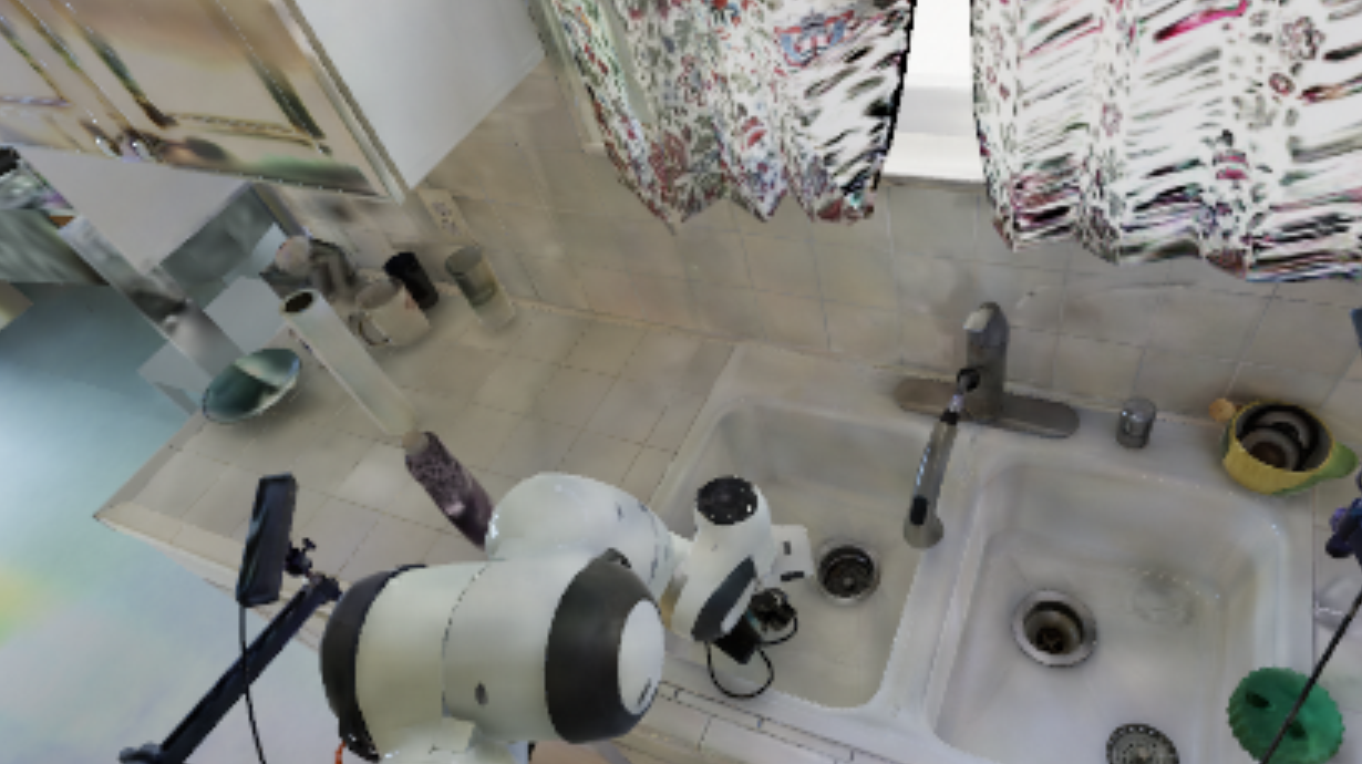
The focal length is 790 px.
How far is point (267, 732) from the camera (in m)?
2.02
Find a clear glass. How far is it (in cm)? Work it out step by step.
Pixel: (473, 280)
Opposite edges: (458, 252), (504, 323)
Span in the image = √((504 − 458)² + (323 − 252)²) = 85 px
Physical span ≈ 14.3 cm
Depth = focal length × physical span ÷ span in the image = 790 × 14.3 ÷ 85 = 132.9 cm
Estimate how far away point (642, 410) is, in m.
1.26
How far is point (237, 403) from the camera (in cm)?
142.1
